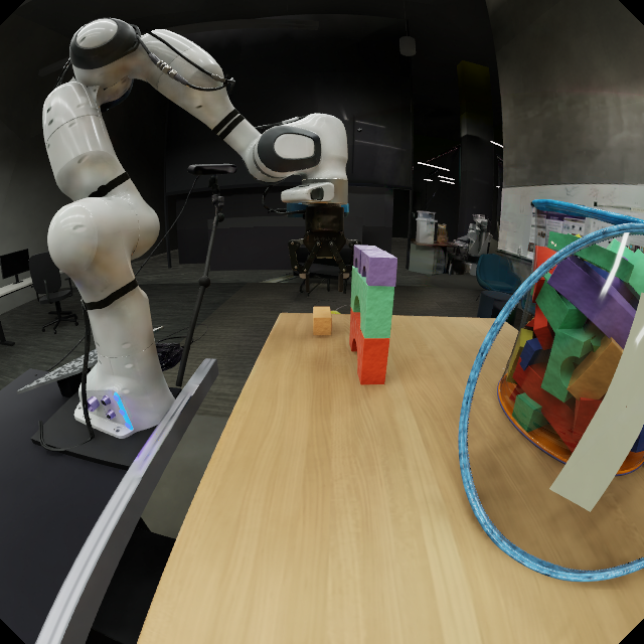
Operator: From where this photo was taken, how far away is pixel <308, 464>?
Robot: 11.2 in.
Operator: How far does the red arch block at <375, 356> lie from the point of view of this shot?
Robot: 16.4 in.
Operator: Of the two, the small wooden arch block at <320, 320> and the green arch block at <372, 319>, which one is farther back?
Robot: The small wooden arch block.
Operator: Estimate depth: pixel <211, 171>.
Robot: 31.0 in.
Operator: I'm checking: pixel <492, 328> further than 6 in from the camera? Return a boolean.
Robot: True
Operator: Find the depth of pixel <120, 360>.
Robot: 15.9 in.
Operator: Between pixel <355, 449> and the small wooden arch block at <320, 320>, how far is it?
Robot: 12.7 in.
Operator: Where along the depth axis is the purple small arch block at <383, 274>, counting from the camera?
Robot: 14.8 in.
